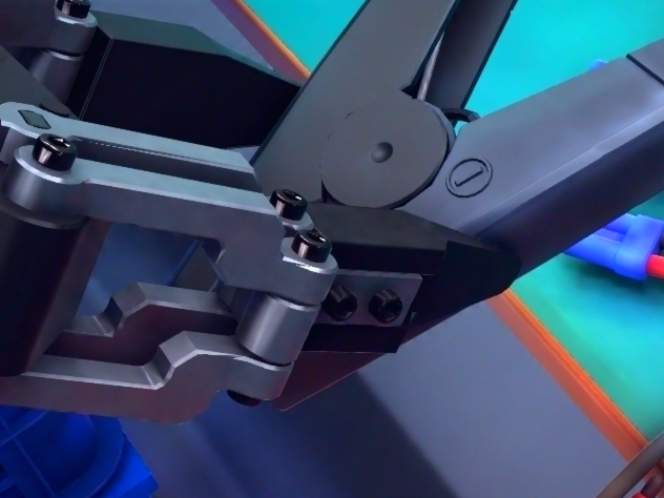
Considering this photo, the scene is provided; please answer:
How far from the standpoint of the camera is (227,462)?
1.561 meters

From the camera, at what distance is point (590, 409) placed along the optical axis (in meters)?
0.603

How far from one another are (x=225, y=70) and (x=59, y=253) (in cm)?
10.9

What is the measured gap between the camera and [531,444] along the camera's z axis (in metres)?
1.491

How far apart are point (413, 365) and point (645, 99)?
121.9 centimetres

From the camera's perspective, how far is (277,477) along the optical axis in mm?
1539

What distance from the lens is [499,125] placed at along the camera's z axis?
36.3 centimetres

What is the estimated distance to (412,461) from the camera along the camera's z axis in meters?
1.512

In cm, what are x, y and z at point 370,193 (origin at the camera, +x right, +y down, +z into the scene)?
(0.7, -1.0, 36.5)

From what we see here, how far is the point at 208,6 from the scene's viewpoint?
1891 millimetres

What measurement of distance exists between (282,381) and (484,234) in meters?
0.063

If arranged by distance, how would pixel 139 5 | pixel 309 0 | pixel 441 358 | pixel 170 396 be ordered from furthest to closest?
pixel 139 5, pixel 441 358, pixel 309 0, pixel 170 396

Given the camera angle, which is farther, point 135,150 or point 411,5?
point 411,5

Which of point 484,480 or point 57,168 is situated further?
point 484,480

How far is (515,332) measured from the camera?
0.638 metres

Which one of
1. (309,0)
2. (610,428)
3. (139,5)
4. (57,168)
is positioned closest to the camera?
(57,168)

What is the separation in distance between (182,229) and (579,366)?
0.324m

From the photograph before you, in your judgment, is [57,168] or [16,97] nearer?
[57,168]

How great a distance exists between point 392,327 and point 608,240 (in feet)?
0.906

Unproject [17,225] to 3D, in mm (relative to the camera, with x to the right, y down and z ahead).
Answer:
(-41, -3, 269)

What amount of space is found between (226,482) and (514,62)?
0.916 m

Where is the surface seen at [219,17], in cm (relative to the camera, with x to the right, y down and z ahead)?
(-10.3, -21.1, 187.7)

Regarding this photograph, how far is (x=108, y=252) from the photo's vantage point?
1734mm
